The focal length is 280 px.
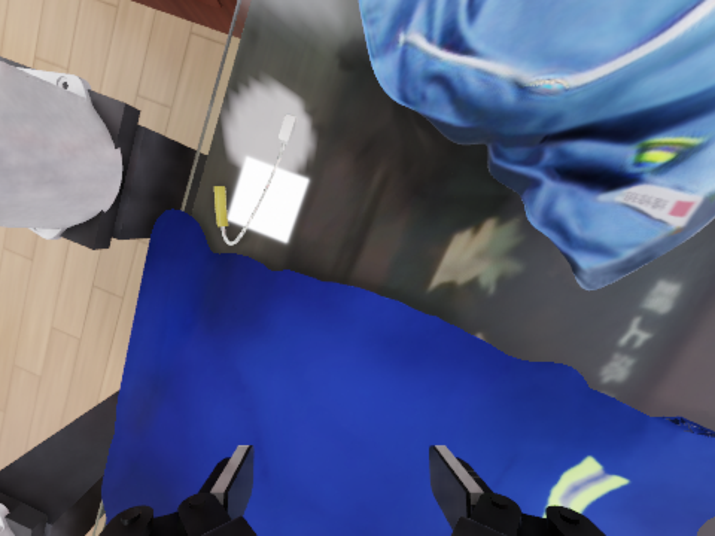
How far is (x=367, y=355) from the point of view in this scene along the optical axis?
32.7cm

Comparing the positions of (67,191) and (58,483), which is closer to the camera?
(67,191)

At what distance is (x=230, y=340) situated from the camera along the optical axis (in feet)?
1.067

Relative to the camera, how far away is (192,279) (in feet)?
1.037

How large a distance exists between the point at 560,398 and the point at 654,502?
0.473 ft

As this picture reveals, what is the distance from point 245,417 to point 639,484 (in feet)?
1.402

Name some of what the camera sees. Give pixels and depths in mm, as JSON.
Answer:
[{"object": "yellow-tipped white cord", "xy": [219, 195], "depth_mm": 299}]

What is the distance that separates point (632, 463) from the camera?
32.1cm

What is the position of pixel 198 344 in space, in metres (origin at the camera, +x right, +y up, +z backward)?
(-0.200, -0.094, -0.326)

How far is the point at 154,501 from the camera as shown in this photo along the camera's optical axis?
0.360 meters

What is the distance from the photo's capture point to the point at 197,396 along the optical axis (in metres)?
0.337

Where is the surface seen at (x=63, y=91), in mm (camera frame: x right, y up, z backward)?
(-298, 177, -249)

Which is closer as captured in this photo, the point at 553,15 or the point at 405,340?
the point at 553,15

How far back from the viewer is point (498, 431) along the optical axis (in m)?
0.336

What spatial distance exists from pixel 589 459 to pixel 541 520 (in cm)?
30.6

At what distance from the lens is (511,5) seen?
0.220 meters

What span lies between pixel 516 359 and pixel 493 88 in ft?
0.860
